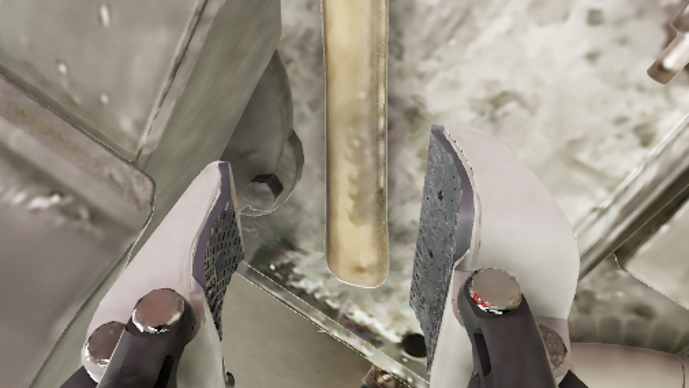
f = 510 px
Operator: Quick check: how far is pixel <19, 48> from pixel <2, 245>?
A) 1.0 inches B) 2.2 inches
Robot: B
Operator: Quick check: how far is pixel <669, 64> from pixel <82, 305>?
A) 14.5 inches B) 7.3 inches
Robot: B
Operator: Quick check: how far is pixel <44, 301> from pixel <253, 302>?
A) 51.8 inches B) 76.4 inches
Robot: A
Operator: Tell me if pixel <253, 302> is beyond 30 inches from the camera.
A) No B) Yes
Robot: B
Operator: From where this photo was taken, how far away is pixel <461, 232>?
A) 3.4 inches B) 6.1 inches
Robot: A
